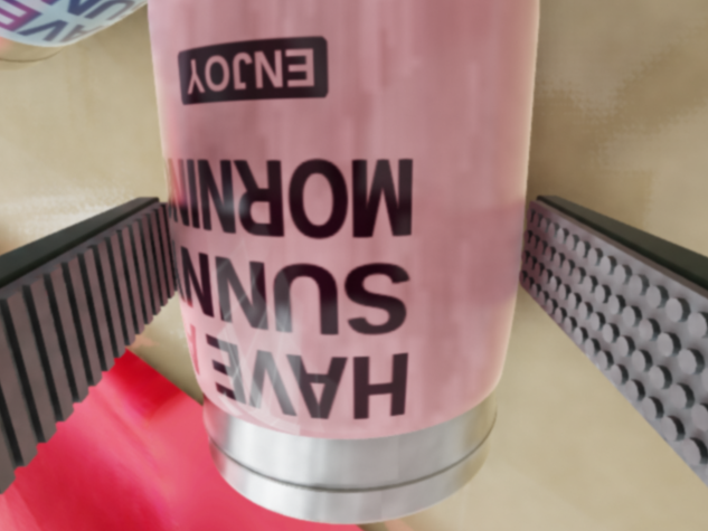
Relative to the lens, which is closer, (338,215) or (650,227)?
(338,215)

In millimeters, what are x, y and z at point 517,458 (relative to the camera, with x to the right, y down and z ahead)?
(58, 68, 162)

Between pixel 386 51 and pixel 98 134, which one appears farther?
pixel 98 134

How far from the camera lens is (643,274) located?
0.216ft

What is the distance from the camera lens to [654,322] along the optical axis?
0.063 meters

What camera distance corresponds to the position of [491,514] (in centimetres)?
17.2

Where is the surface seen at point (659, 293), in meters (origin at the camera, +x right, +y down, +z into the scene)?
(0.042, 0.004, 0.061)

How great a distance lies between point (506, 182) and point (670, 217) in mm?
76

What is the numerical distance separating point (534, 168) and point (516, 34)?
66 mm

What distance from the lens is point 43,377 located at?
0.202 feet

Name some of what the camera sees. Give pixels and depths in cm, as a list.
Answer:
- pink tumbler (327, 189): 7.1 cm

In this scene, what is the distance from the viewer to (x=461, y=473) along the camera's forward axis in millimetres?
99

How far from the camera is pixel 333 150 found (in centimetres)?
6.9

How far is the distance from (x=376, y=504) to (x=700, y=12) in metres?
0.142

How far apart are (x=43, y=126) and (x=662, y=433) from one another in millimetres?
236

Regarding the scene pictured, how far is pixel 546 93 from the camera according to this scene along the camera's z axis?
0.129m

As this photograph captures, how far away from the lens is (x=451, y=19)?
6.7 centimetres

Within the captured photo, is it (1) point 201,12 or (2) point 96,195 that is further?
(2) point 96,195
